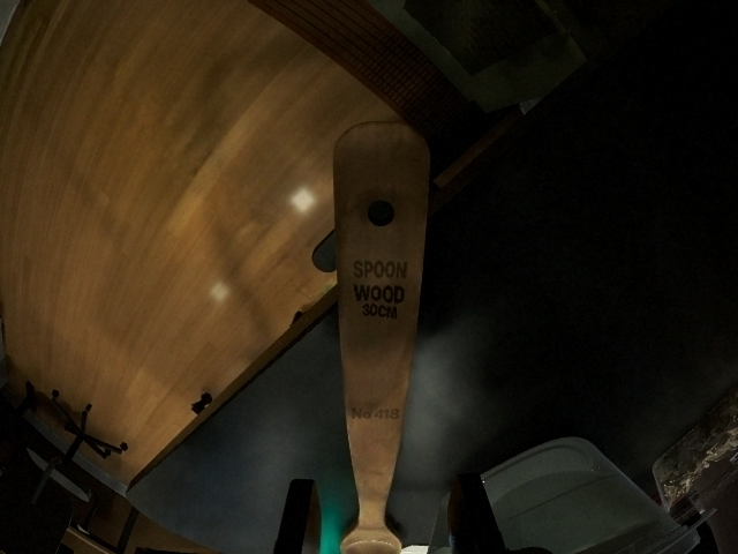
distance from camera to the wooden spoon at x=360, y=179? roughly 68 millimeters
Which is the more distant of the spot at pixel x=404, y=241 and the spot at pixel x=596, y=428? the spot at pixel x=596, y=428
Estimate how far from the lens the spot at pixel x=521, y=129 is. roughly 73 millimeters
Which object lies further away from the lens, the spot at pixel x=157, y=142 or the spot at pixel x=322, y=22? the spot at pixel x=157, y=142
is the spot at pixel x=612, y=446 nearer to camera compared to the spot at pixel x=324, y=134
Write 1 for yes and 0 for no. 1
